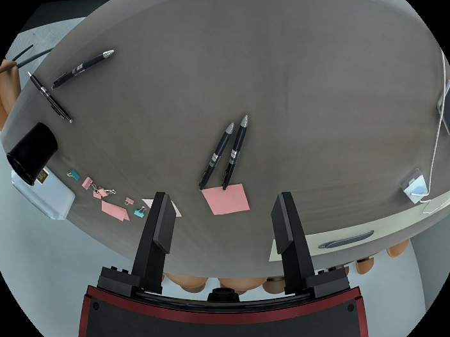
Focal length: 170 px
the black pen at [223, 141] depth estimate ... 21.1 centimeters
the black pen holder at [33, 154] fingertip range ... 35.0 centimeters
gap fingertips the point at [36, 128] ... 38.1 centimeters
